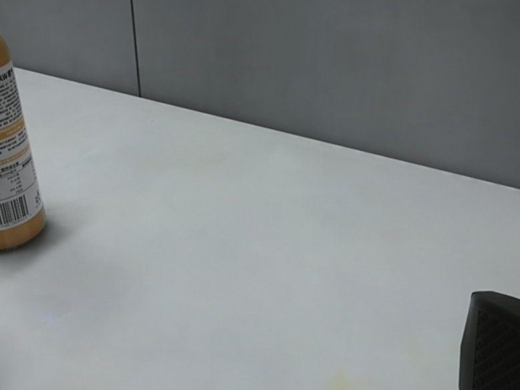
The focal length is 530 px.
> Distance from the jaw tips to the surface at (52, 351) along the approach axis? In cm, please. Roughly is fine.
17 centimetres
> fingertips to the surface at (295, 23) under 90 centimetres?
Yes
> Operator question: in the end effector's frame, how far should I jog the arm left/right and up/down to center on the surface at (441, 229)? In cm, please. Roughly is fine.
Right: 15 centimetres, down: 5 centimetres
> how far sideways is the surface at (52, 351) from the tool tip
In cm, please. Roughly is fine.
Left: 9 centimetres
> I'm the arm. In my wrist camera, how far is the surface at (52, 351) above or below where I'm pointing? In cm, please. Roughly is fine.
Down: 9 centimetres
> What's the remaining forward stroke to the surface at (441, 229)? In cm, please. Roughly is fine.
27 centimetres
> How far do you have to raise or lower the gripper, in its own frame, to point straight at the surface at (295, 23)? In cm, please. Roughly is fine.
Up: 10 centimetres
